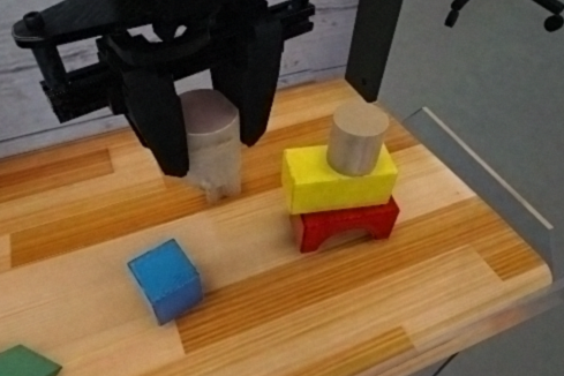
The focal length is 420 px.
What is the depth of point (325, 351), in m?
0.228
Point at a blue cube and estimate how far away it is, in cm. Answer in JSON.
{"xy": [167, 264], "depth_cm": 23.0}
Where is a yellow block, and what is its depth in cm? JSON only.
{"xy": [317, 190], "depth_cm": 23.7}
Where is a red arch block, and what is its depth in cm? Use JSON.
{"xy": [318, 223], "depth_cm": 24.8}
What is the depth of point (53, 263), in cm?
26.3
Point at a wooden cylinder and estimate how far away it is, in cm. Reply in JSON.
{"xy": [207, 172], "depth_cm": 17.1}
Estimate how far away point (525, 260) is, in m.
0.267
